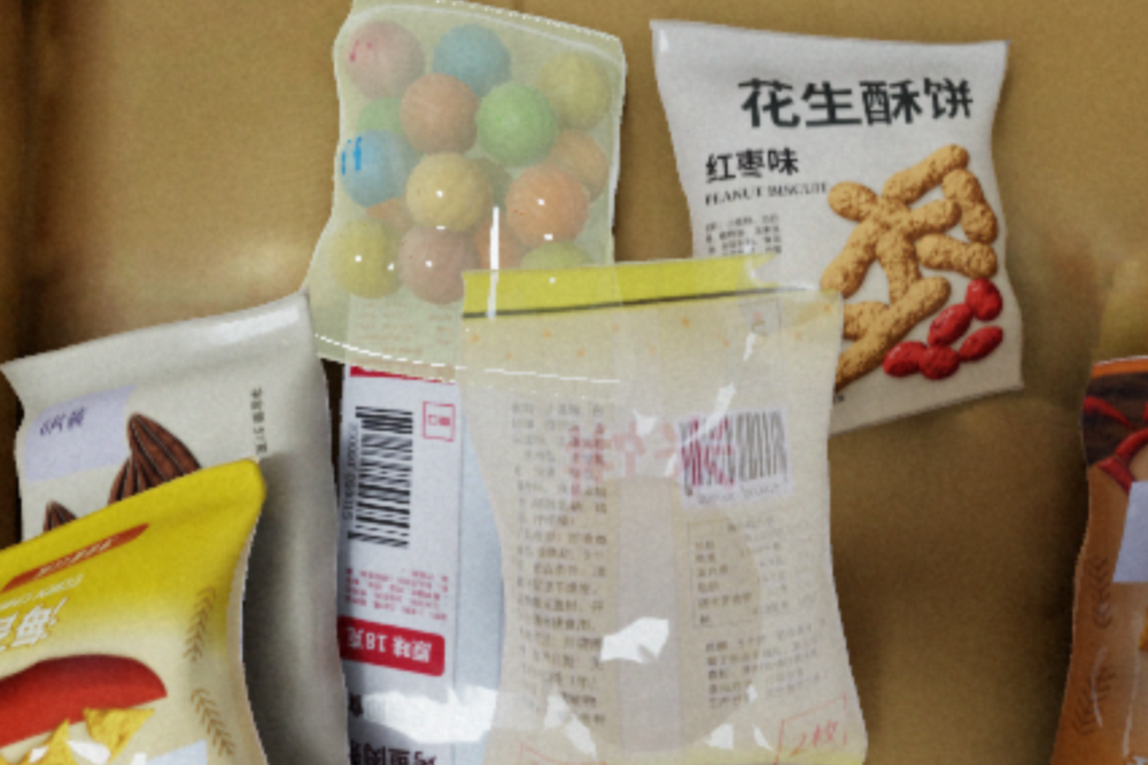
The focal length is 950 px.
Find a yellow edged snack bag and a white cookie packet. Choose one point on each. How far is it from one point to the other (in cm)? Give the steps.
Yellow edged snack bag: pixel (580, 437), depth ≈ 18.9 cm
White cookie packet: pixel (753, 157), depth ≈ 20.6 cm
Offset in the image plane ≈ 7.1 cm
Depth offset = 20.6 − 18.9 = 1.7 cm
Straight-line distance = √(offset in the image plane² + depth offset²) = √(7.1² + 1.7²) = 7.3 cm
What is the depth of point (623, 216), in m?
0.233
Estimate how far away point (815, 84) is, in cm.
21.1
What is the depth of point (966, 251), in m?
0.206
